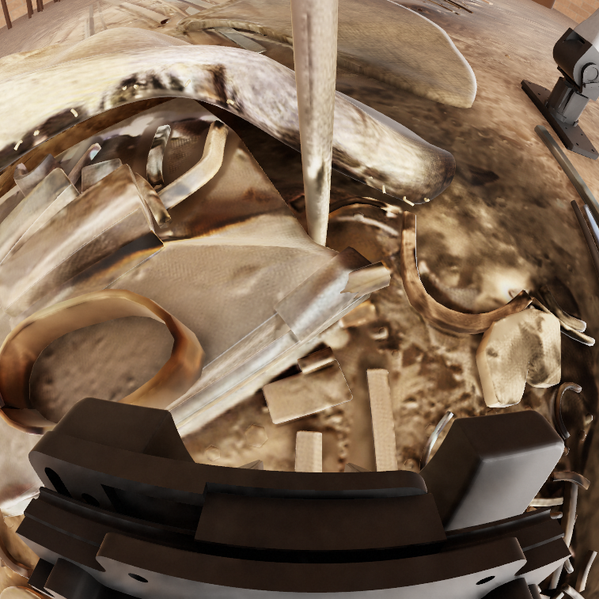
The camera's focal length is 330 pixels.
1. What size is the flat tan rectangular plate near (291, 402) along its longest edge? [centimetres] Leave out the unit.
5.1
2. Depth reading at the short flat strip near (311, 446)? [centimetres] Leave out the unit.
18.3
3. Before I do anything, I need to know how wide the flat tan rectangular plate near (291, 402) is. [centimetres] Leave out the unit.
2.7
